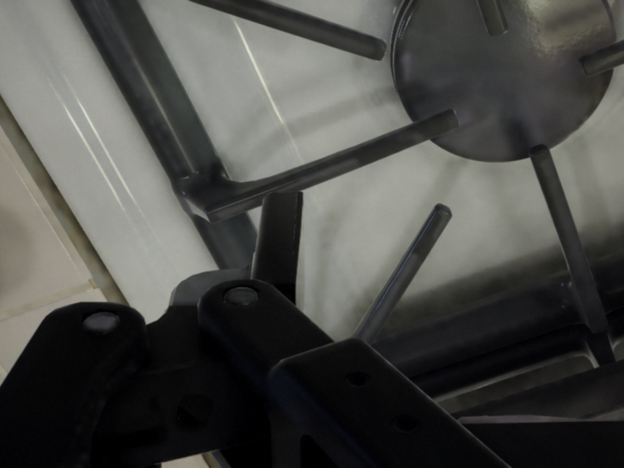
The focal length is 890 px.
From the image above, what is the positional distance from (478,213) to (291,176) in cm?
10.8

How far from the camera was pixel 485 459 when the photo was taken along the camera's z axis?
0.09 meters

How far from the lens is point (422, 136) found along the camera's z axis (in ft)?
1.00

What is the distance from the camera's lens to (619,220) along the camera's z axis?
1.270 feet

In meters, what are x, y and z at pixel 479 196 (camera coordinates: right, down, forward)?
(0.072, -0.016, 0.382)

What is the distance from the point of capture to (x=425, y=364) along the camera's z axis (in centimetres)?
38.0

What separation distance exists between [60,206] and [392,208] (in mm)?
139

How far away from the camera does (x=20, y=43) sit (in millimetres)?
319

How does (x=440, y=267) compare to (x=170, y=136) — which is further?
(x=440, y=267)

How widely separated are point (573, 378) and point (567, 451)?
264 mm

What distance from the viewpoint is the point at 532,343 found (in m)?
0.38

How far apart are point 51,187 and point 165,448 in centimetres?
25.4

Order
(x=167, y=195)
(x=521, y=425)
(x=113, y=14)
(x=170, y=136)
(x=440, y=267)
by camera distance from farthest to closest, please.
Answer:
(x=440, y=267) → (x=167, y=195) → (x=170, y=136) → (x=113, y=14) → (x=521, y=425)

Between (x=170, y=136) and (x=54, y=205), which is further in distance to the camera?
(x=54, y=205)

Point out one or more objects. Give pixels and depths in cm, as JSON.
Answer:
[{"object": "burner grate", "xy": [210, 205], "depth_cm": 32.1}]

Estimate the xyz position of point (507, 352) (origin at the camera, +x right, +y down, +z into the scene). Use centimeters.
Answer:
(8.3, 5.0, 37.7)

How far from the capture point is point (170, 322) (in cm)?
12.7

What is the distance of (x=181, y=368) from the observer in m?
0.12
